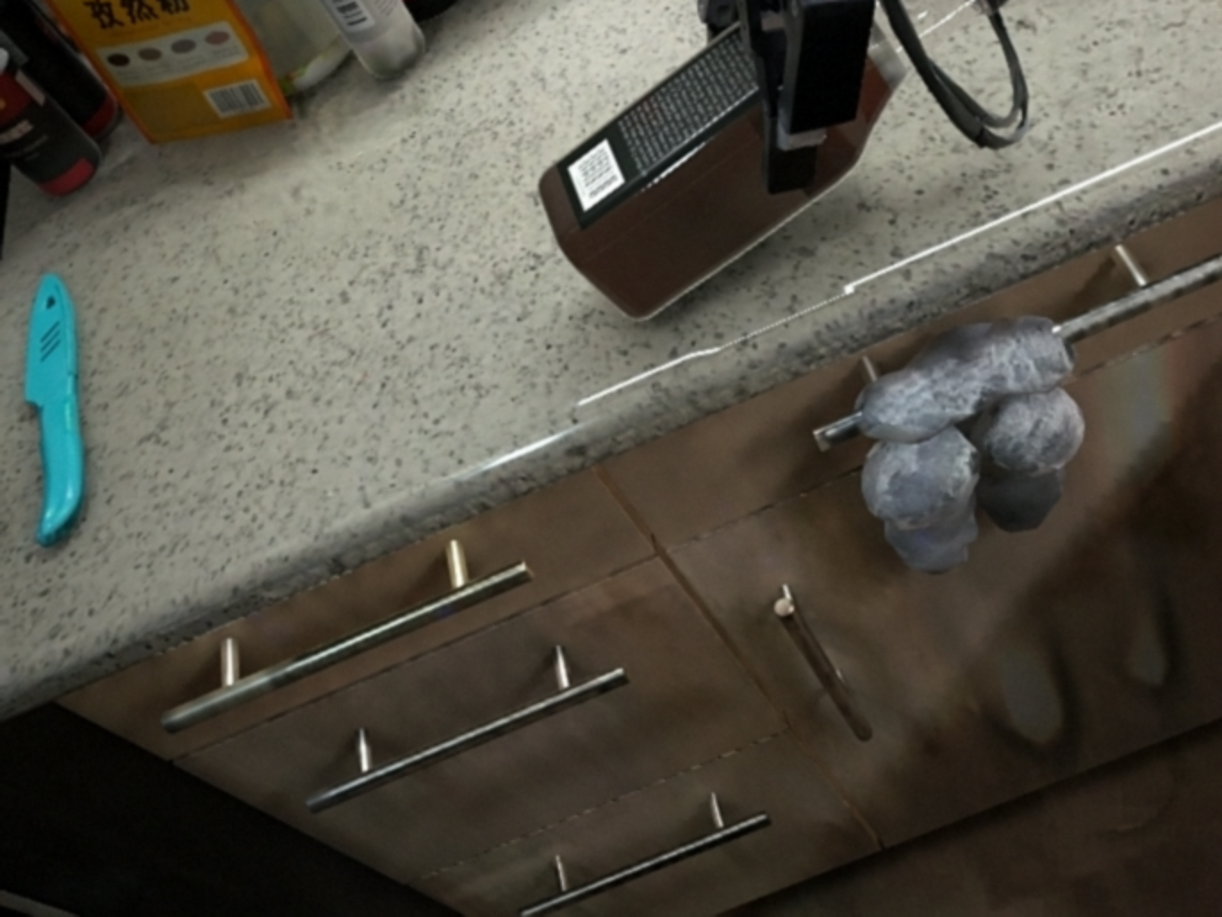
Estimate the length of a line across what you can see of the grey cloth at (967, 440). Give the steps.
Actual span ≈ 10.9 cm
Endpoints: (862, 491), (1066, 393)
Span in the image = sqrt((1066 - 862)^2 + (491 - 393)^2) = 226 px
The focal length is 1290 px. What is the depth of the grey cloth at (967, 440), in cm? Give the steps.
Depth = focal length * actual span / span in the image = 1290 * 10.9 / 226 = 62.2 cm
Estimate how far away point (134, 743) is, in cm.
72.7
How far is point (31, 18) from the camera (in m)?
0.78
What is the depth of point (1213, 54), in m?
0.57
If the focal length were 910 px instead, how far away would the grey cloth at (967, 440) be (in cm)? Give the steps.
Depth = focal length * actual span / span in the image = 910 * 10.9 / 226 = 43.9 cm
